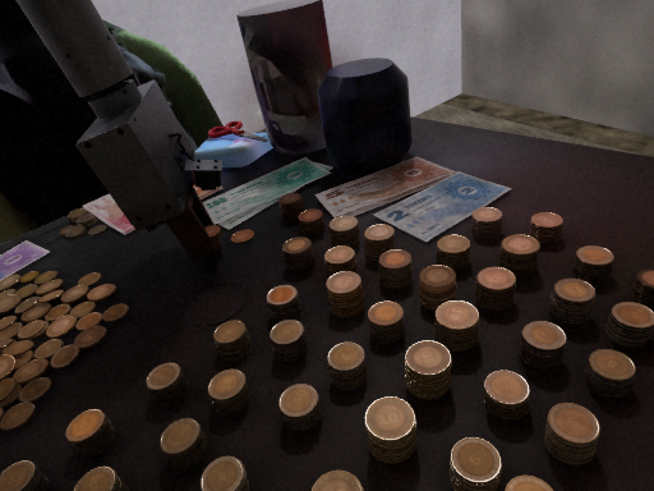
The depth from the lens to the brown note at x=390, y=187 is 54 cm.
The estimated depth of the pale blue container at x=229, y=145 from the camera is 70 cm.
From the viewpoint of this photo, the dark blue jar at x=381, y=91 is 52 cm away.
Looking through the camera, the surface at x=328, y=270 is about 41 cm away.
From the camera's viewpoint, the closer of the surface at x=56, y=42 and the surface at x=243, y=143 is the surface at x=56, y=42.
